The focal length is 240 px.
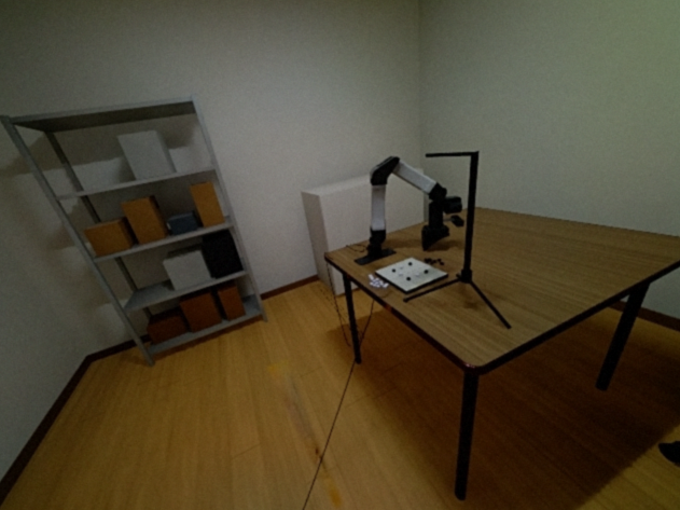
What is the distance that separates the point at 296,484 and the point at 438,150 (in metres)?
2.743

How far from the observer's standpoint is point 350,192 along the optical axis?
1.954 m

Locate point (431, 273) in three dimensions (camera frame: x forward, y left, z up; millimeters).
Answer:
(961, -323, -65)

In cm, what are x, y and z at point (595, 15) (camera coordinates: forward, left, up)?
(145.3, -130.6, 126.1)

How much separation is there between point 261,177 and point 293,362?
149.9 centimetres

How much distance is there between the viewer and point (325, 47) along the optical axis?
77.47 inches

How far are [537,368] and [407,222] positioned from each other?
134.3cm

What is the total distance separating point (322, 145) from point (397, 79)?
3.109ft

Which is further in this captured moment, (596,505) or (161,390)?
(161,390)

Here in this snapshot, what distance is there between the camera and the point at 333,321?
1949 mm

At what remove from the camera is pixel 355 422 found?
123.3cm

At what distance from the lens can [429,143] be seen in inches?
101.83

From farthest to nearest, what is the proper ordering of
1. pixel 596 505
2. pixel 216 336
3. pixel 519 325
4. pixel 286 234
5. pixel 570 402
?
1. pixel 286 234
2. pixel 216 336
3. pixel 570 402
4. pixel 596 505
5. pixel 519 325

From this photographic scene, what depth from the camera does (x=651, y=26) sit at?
4.363 feet

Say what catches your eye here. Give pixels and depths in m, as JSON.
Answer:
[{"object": "white go board", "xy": [383, 274], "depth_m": 0.997}]

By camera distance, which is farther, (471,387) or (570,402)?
(570,402)

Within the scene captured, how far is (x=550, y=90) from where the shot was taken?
1697 mm

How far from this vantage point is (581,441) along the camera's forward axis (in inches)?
43.93
